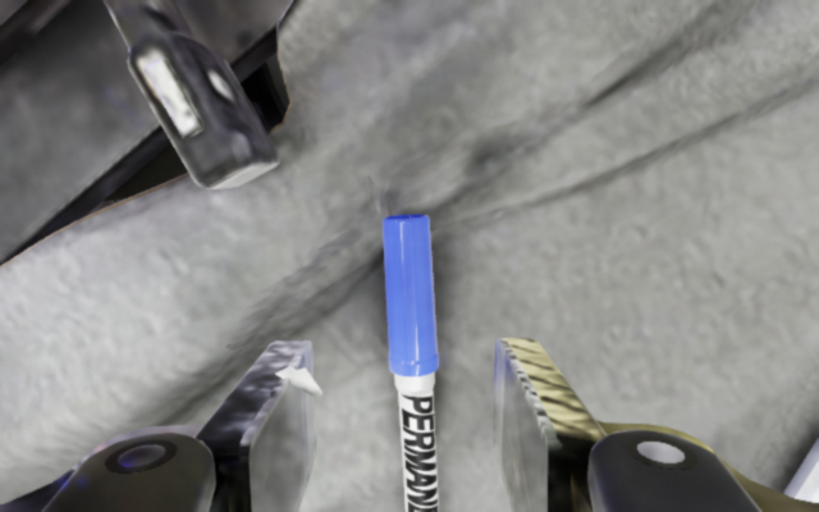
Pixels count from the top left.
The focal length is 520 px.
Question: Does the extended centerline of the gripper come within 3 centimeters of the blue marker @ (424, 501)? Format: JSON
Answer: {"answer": false}

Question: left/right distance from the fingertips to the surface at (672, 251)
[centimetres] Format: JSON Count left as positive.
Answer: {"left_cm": -8.7}

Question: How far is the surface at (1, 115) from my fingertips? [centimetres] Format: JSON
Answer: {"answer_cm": 15.2}

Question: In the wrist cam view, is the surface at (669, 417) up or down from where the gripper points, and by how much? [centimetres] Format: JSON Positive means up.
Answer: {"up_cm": -4.0}

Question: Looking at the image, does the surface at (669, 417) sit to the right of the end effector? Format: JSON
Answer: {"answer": true}

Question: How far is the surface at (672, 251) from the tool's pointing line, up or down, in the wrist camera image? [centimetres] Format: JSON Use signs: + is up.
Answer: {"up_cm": 1.5}

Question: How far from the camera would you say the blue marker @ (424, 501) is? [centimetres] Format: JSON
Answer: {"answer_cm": 16.2}

